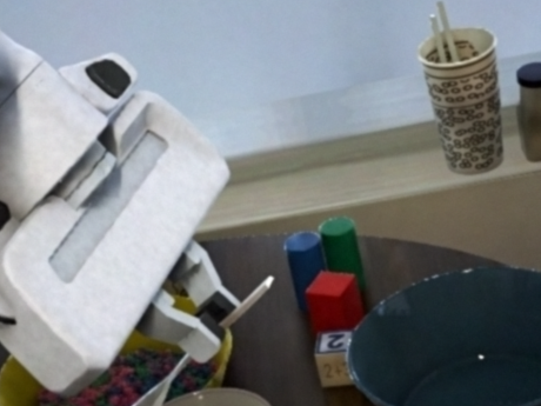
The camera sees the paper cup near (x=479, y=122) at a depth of 1.721 m.
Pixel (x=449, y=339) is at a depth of 1.145 m.
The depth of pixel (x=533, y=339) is 1.128 m.
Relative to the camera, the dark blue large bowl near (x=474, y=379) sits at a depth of 1.129 m.
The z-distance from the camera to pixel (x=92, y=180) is 0.788 m.
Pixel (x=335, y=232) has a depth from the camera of 1.237 m.
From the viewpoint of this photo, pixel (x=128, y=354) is 1.193 m away.
